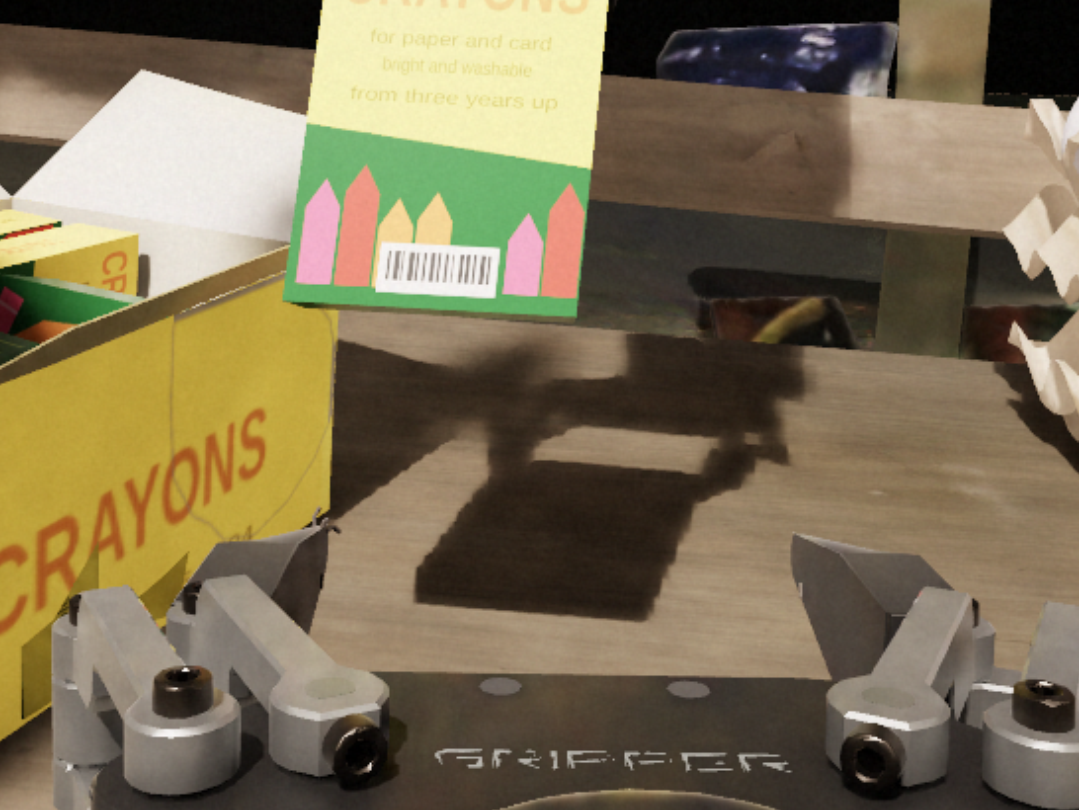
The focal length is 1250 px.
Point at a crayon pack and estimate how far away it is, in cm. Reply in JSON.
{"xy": [441, 99], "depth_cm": 29.6}
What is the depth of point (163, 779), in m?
0.107
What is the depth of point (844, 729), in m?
0.114
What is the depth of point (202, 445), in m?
0.373
